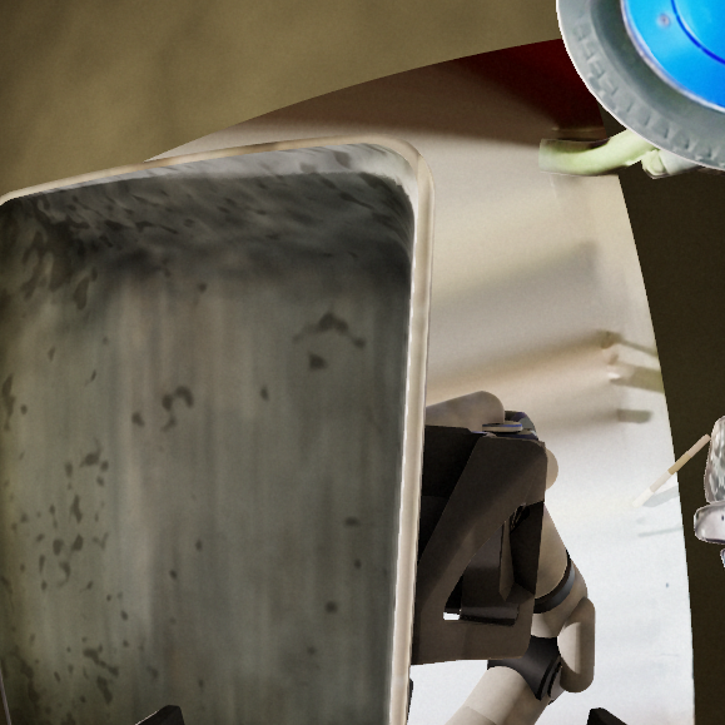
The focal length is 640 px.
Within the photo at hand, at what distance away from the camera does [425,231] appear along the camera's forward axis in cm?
9.5

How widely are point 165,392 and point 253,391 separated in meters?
0.026

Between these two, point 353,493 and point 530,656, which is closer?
point 353,493

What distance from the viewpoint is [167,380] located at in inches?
6.44

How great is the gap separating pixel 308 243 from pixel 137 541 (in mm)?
91

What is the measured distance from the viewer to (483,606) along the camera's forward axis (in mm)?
172

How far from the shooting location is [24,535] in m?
0.136

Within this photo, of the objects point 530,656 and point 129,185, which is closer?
point 129,185

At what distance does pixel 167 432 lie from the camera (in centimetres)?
16.4

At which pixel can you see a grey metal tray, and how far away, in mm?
(214, 540), 160 mm

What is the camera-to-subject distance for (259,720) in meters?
0.156

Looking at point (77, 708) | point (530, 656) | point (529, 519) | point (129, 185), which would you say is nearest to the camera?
point (129, 185)

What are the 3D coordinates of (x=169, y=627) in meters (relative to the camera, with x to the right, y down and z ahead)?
(-0.055, 0.073, 0.164)

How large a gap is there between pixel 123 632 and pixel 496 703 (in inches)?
17.29

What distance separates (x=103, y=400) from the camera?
0.157 metres

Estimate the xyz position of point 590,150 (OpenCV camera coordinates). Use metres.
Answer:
(0.274, -0.270, 0.736)

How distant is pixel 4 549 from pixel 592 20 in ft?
2.064

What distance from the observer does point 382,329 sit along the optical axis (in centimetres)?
14.4
